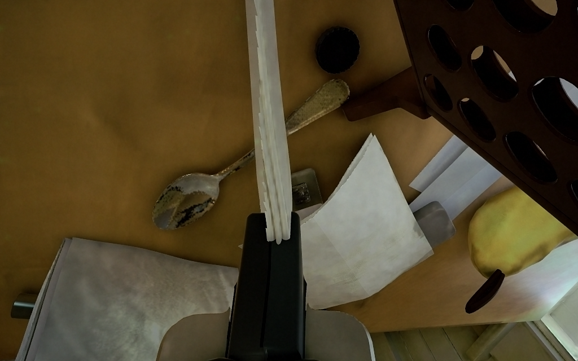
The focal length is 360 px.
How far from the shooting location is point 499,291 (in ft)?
1.67

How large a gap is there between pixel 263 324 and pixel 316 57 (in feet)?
0.72

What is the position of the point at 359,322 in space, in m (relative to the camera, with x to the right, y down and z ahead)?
(0.013, 0.026, 0.065)

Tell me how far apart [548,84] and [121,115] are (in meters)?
0.24

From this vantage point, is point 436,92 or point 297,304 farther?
point 436,92

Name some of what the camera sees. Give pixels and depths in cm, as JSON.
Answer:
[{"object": "white folded napkin", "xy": [274, 127], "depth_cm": 6.2}, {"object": "grey slab", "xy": [436, 230], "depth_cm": 36.4}, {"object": "black disc", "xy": [343, 41], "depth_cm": 24.8}, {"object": "silver spoon", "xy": [174, 199], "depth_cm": 29.4}]

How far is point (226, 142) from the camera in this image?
0.28 meters

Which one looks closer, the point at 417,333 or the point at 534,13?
the point at 534,13

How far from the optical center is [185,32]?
22.8cm

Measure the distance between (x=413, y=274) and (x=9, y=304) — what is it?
1.400 feet

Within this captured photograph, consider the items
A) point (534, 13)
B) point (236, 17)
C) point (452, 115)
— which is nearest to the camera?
point (534, 13)

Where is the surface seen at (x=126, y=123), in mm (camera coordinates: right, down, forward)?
(-116, -41, 254)

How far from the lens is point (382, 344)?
3.590 feet

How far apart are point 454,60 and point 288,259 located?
16.8cm

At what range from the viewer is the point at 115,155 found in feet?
0.88

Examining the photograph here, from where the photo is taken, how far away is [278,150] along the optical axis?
0.219 ft

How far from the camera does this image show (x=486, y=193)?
1.245ft

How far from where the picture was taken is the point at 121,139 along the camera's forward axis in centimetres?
26.1
